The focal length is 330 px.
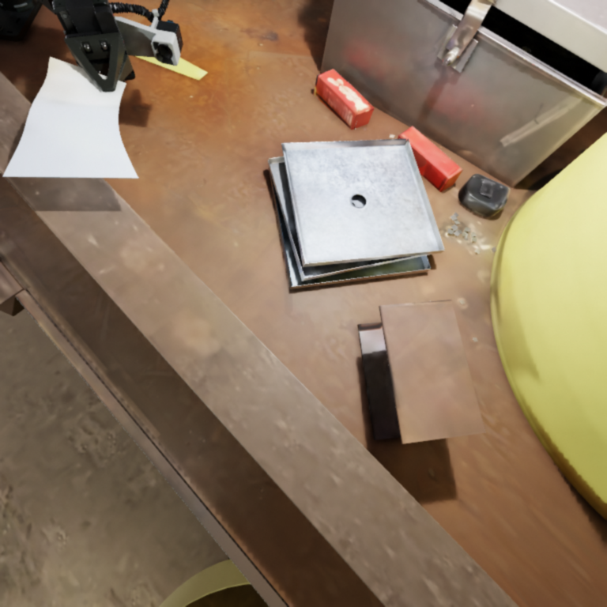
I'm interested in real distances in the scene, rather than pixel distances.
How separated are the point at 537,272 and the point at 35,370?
1.41 m

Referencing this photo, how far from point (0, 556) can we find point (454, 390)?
1316 millimetres

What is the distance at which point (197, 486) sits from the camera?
1.379 ft

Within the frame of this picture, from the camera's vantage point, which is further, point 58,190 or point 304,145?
point 304,145

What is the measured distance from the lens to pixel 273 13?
2.476 feet

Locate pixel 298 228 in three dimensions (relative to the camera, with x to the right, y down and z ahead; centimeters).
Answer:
(-0.8, -12.0, 53.1)

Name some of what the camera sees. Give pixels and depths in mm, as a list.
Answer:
- silver metal plate [324,234]: 532 mm
- plain red box [425,156]: 602 mm
- rusty girder offcut [412,392]: 388 mm
- black tape measure [492,202]: 589 mm
- white curved sheet [87,134]: 413 mm

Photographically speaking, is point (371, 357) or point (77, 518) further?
point (77, 518)

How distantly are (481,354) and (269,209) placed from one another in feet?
1.38

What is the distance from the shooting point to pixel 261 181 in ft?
1.94

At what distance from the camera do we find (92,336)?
0.47 m

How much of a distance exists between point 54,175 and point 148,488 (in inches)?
38.22

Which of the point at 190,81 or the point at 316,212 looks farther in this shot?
the point at 190,81

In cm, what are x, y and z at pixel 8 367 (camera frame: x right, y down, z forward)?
(-98.3, 21.5, 110.5)

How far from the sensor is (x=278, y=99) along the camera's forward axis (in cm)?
66.4

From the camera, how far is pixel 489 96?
1.815 ft

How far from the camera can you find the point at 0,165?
443 mm

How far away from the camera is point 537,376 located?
456mm
